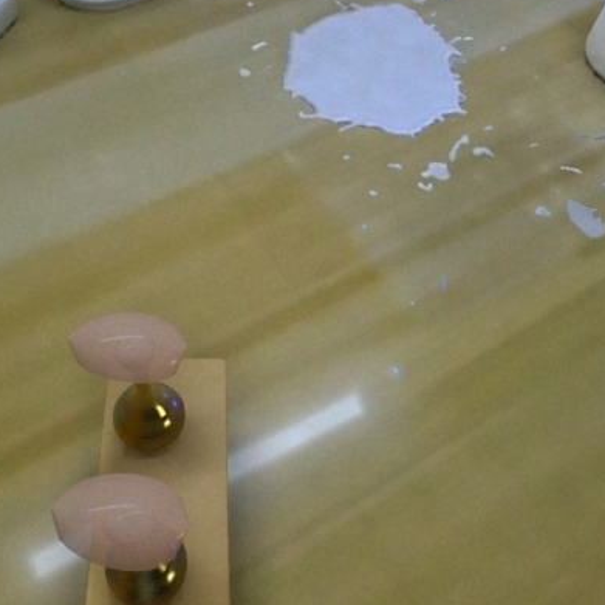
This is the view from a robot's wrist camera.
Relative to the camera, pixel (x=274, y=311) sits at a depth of 0.147 m.
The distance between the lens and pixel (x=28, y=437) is 0.125 m.
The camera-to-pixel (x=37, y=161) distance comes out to 0.163 m.
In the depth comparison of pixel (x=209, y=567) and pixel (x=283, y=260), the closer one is pixel (x=209, y=567).
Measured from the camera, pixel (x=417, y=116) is 0.184 m away.
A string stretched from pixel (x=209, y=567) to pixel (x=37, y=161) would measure 0.115 m.
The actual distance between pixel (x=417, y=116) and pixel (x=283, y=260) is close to 0.061 m.
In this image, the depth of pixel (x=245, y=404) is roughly 0.135 m.
